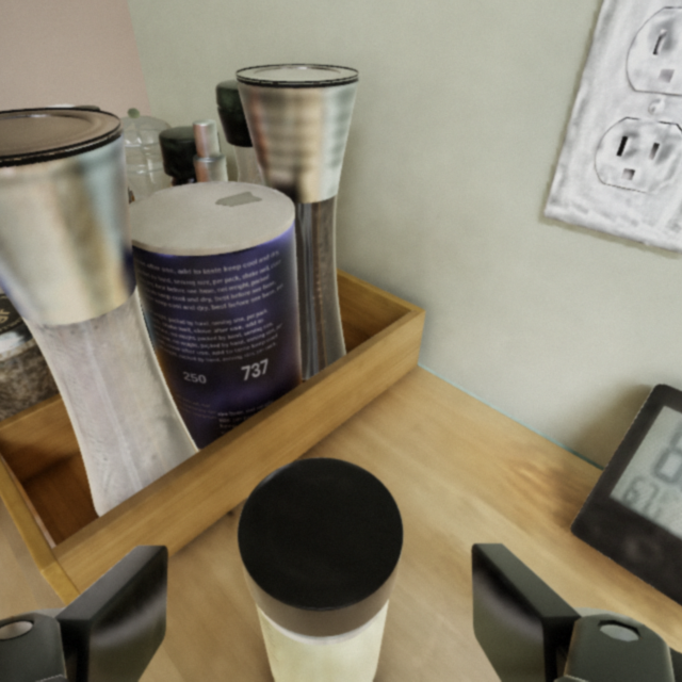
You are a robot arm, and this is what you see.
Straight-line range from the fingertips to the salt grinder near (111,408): 5.1 in.
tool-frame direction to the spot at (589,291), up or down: Up.
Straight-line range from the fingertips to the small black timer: 7.7 in.
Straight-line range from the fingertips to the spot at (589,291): 8.4 in.
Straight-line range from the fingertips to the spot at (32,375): 8.5 in.
